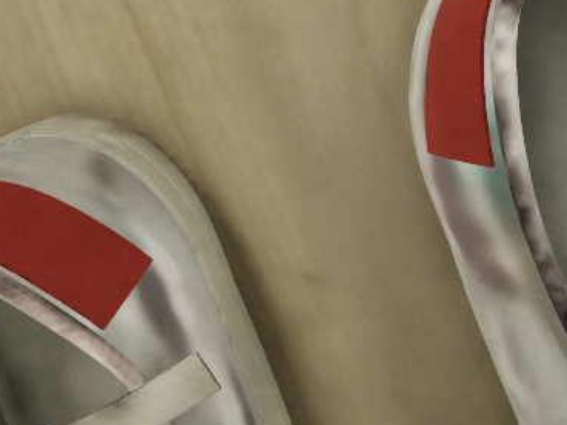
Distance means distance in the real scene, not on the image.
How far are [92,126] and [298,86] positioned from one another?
0.051 m

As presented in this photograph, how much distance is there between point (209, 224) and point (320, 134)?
1.42 inches

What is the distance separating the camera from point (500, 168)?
12.6cm

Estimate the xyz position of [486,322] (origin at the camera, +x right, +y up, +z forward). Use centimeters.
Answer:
(4.3, -2.3, 16.4)

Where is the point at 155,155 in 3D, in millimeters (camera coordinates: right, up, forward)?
(-31, 14, 191)

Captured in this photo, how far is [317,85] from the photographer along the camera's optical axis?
19.2 cm

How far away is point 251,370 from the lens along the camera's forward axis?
190 millimetres

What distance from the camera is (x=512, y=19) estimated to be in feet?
0.355

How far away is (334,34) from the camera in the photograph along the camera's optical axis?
188 millimetres

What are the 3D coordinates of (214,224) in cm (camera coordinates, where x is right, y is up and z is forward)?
(-1.8, -0.3, 20.4)

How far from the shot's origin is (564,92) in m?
0.168

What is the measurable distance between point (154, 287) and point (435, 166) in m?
0.060

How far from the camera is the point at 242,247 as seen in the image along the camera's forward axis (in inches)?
8.09

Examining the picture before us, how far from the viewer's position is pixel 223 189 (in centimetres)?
20.1

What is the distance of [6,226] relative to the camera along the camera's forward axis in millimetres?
136

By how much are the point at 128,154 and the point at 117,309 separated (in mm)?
46
